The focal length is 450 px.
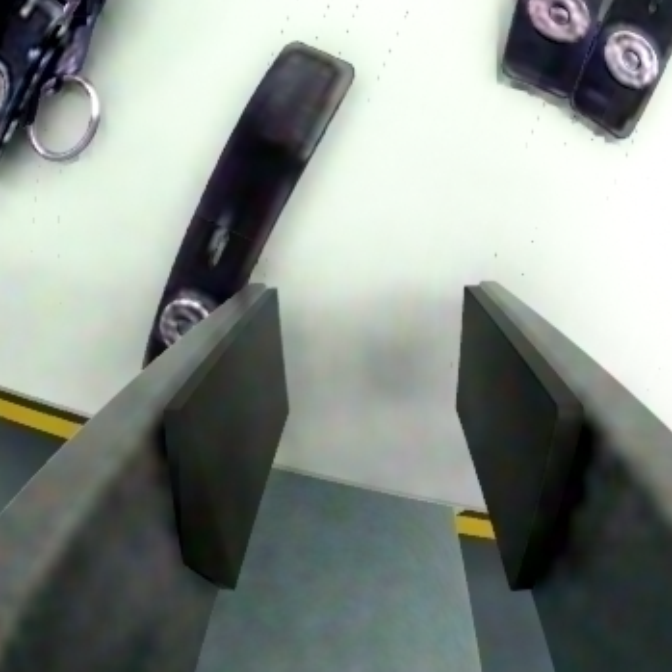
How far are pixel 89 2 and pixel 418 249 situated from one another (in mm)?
104

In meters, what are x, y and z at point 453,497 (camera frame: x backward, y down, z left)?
(-0.130, 0.050, -0.037)

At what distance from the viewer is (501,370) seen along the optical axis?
0.194ft

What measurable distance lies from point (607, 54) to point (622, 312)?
0.07m

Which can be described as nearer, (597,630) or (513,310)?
(597,630)

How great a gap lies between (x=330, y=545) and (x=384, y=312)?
3.73 inches

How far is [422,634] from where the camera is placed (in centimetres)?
12.7

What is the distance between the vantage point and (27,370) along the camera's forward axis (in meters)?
0.12

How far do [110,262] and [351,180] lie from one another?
2.62 inches

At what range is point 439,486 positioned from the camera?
12.8cm

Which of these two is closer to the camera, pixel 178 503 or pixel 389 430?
pixel 178 503

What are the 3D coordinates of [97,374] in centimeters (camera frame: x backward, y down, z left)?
(-12.3, 0.9, 7.3)

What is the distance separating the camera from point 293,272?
109 mm

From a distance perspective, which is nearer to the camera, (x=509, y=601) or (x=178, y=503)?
(x=178, y=503)

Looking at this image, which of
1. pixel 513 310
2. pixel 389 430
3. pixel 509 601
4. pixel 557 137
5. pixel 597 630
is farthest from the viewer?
pixel 509 601

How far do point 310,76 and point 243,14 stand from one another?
0.03 metres

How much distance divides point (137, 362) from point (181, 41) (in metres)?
0.09

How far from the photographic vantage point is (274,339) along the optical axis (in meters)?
0.09

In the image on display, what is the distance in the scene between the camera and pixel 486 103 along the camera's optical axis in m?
0.09

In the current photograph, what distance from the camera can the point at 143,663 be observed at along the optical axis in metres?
0.03

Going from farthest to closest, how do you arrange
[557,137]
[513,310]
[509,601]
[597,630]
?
1. [509,601]
2. [557,137]
3. [513,310]
4. [597,630]

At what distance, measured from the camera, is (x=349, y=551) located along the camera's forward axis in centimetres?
15.2

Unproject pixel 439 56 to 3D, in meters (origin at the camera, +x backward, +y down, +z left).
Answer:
(-0.088, -0.066, -0.022)
